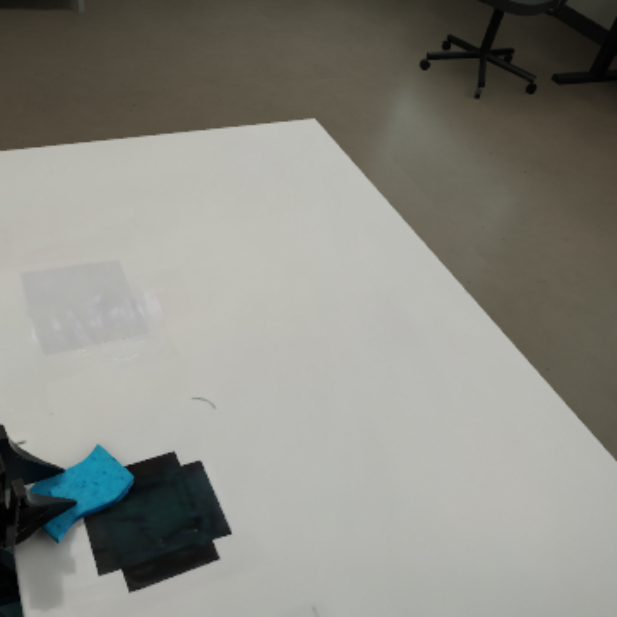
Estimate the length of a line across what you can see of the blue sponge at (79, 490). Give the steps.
Actual span ≈ 6.4 cm
Opposite edges: (65, 469), (95, 512)
Span in the image = sqrt((95 - 65)^2 + (512 - 469)^2) = 52 px
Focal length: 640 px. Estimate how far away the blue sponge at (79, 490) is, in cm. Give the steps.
Distance from the camera = focal length * actual span / span in the image = 640 * 6.4 / 52 = 78.8 cm
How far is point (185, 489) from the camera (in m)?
0.781
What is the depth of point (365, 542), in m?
0.762
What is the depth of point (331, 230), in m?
1.184
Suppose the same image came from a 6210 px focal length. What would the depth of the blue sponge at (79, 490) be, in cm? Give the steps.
Distance from the camera = focal length * actual span / span in the image = 6210 * 6.4 / 52 = 764.3 cm
